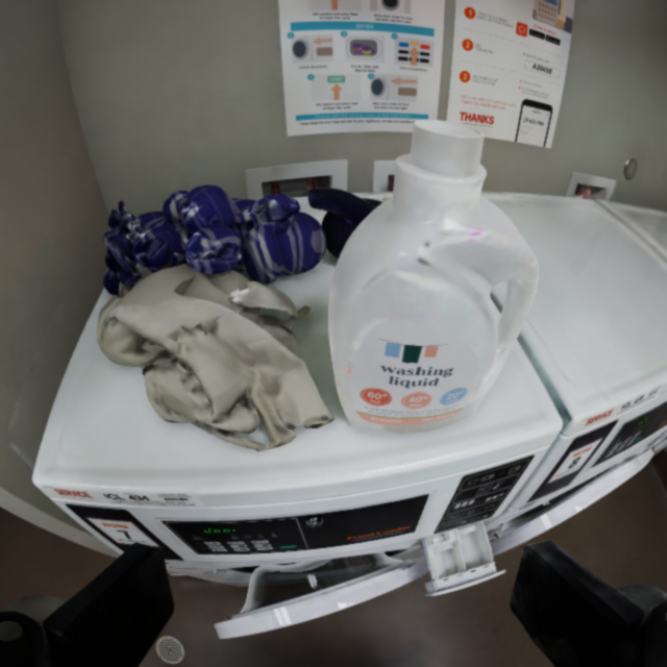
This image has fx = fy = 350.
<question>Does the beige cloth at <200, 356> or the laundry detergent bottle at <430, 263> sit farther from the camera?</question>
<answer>beige cloth</answer>
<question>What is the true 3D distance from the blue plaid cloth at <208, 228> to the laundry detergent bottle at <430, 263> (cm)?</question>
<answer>32.6</answer>
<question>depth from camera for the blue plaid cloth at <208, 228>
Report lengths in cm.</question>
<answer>42.3</answer>
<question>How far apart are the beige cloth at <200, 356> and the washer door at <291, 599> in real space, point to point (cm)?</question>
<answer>48.3</answer>
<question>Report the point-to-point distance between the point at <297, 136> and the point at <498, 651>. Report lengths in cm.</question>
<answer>189.9</answer>
